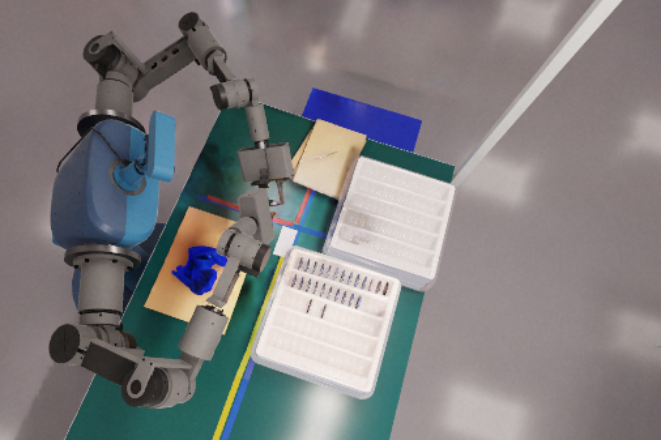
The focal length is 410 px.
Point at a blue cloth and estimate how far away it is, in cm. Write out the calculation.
Position in the image: (200, 268)
Opposite edges: (188, 258), (215, 279)
Apparent size = sqrt((215 - 188)^2 + (279 - 258)^2) = 34 px
Physical size: about 10.6 cm
Depth = focal length * physical size / apparent size = 410 * 10.6 / 34 = 127.8 cm
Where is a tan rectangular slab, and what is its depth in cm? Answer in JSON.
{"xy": [331, 135], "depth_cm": 139.6}
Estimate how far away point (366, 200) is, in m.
1.26
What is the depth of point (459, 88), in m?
2.48
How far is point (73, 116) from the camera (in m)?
2.29
